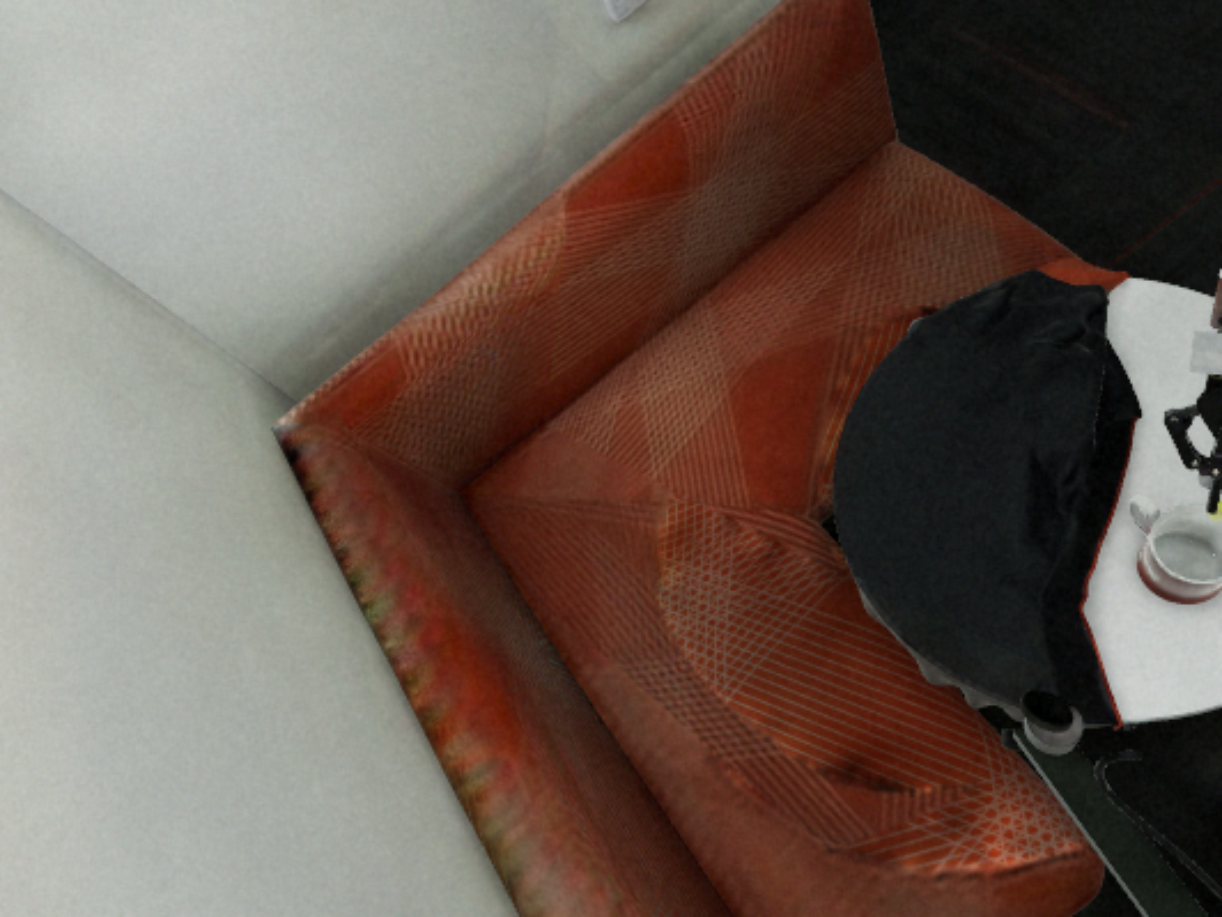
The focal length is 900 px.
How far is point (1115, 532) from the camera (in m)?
1.105
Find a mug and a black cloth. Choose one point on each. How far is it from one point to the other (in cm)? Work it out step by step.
Mug: at (1211, 550), depth ≈ 105.3 cm
Black cloth: at (1004, 561), depth ≈ 112.2 cm
Gap in the image plane ≈ 21.1 cm
Depth gap = 112.2 - 105.3 = 6.9 cm
Distance = sqrt(gap in the image plane^2 + depth gap^2) = sqrt(21.1^2 + 6.9^2) = 22.2 cm
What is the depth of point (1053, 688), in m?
1.055
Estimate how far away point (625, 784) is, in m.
1.386
